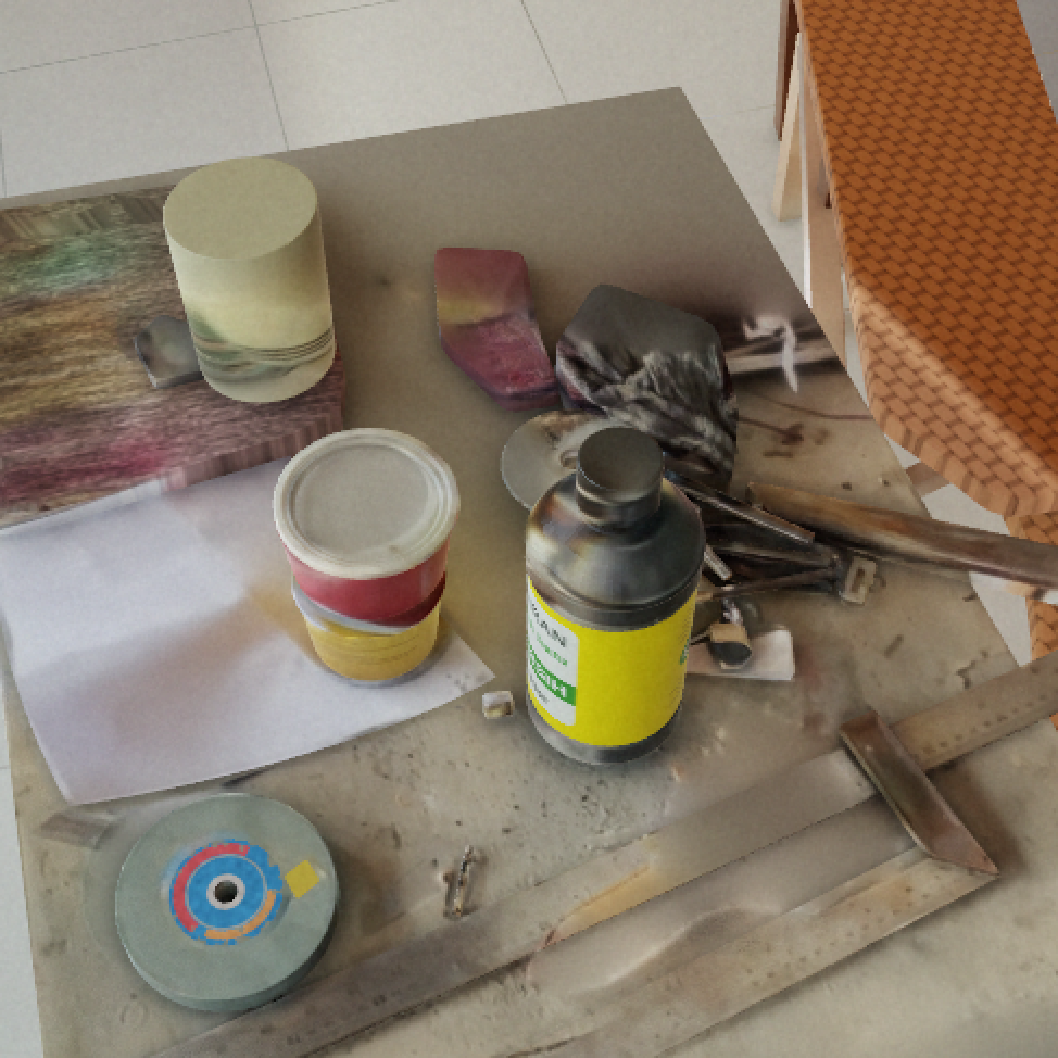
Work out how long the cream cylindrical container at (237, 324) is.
6.5 inches

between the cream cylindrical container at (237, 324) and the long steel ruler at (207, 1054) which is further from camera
The cream cylindrical container

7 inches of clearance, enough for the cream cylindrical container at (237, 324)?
Yes

